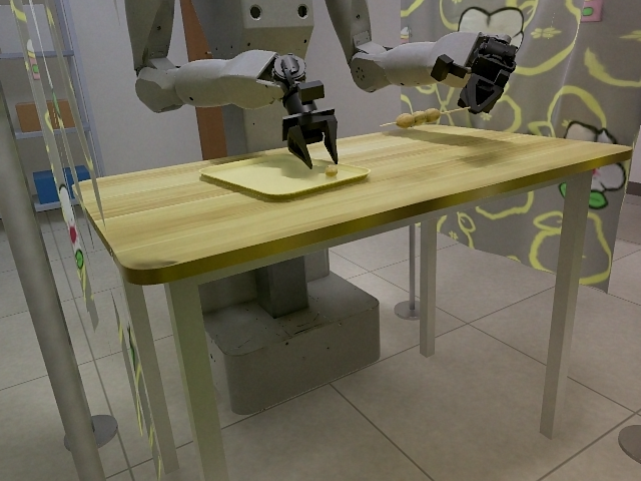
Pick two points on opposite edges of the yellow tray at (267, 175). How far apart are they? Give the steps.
True size ≈ 26.6 cm
Opposite edges: (221, 183), (365, 167)
Size in pixels = √((365 - 221)² + (183 - 167)²) = 145 px
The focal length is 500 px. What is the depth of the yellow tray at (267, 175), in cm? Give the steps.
Depth = focal length · true size / size in pixels = 500 · 26.6 / 145 = 91.7 cm
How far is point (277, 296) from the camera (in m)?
1.451
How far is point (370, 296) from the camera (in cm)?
155.9
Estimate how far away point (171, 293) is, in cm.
64.3
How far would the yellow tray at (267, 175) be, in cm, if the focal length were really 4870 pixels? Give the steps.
Depth = focal length · true size / size in pixels = 4870 · 26.6 / 145 = 893.4 cm
